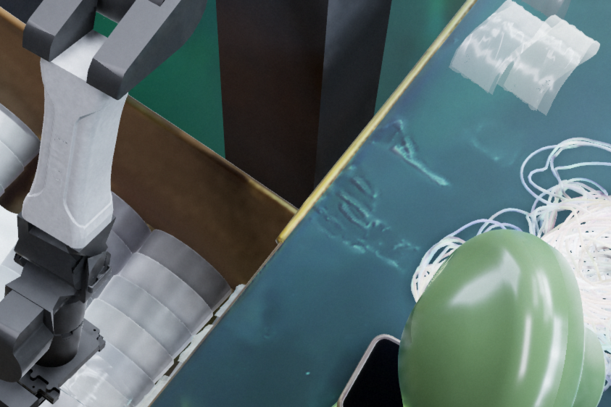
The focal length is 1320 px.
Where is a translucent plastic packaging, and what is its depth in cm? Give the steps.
Location: (537, 64)
Opposite edges: (528, 47), (567, 78)
Span in the image = √((567 - 528)² + (78 - 47)²) = 50 px
Physical span ≈ 4.6 cm
Distance from the camera = focal length × physical span / span in the image = 1320 × 4.6 / 50 = 121.4 cm
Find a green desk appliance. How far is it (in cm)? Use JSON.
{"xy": [514, 366], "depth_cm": 81.8}
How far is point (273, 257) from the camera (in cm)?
116.7
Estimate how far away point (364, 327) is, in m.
1.141
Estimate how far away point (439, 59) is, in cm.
124.0
